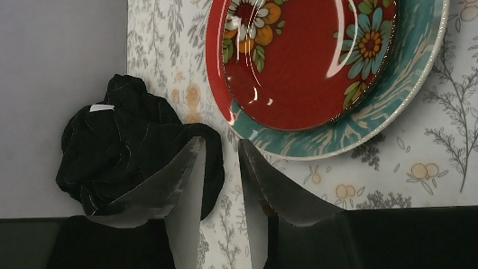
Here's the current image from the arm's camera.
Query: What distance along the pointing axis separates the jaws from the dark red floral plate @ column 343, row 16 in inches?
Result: ~4.5 in
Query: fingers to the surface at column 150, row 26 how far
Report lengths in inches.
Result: ~14.4 in
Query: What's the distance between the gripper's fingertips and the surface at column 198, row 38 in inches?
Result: ~10.2 in
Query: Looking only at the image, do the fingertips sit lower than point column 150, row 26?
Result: yes
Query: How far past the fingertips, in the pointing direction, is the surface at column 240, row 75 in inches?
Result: ~5.1 in
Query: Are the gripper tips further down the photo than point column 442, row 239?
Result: no
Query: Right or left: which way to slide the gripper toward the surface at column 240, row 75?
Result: right
